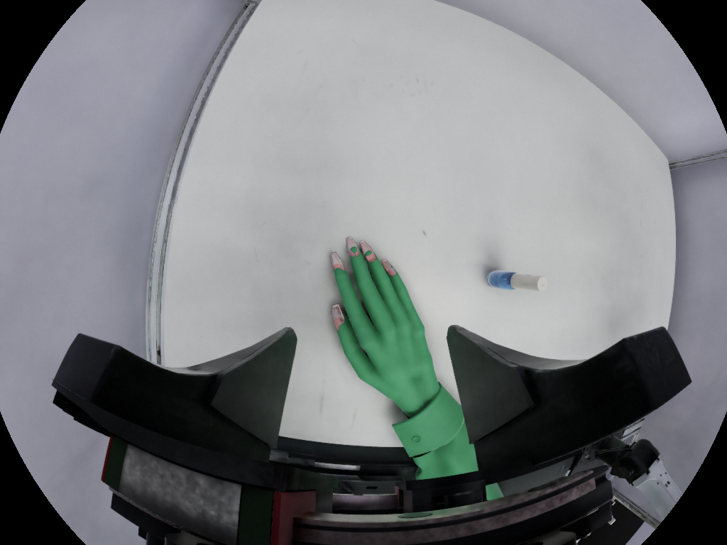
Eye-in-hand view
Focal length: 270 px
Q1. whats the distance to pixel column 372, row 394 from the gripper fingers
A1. Around 194 millimetres to pixel column 372, row 394.

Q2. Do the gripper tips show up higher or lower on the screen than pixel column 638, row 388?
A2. The gripper tips are higher in the frame.

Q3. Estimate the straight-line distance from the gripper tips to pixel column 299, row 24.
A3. Roughly 421 millimetres.

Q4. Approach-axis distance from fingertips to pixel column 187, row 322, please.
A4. Still 65 millimetres.

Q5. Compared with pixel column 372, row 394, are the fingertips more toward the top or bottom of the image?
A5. The fingertips are closer to the top edge than pixel column 372, row 394.

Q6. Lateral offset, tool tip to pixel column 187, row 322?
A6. Should be 213 millimetres to the left.

